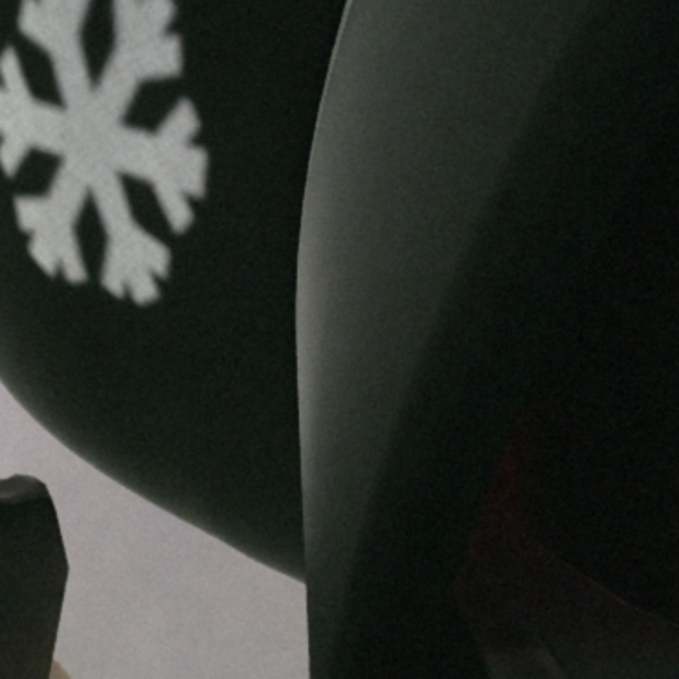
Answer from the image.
Straight-line distance, pixel (211,48) to pixel (33,103) (centimeters)?
Answer:
2.3 cm
Can you tell me which is farther away, pixel (323,619) or pixel (142,228)?
Answer:
pixel (142,228)
Pixel (33,103) and pixel (371,230): which one is nearer to the camera?
Answer:
pixel (371,230)
